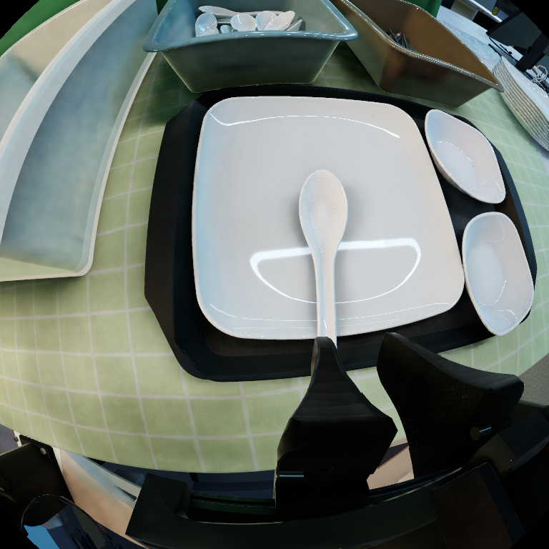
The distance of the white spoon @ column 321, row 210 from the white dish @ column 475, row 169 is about twenty-five centimetres.
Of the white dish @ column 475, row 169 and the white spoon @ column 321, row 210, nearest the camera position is the white spoon.
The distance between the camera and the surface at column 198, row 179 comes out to twenty centimetres.
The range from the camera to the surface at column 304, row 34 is sixteen centimetres.
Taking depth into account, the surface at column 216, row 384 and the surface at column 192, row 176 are eighteen centimetres apart.
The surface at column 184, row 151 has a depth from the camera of nineteen centimetres.
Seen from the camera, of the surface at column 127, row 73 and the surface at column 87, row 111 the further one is the surface at column 127, row 73.
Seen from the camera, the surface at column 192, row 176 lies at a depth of twenty centimetres.
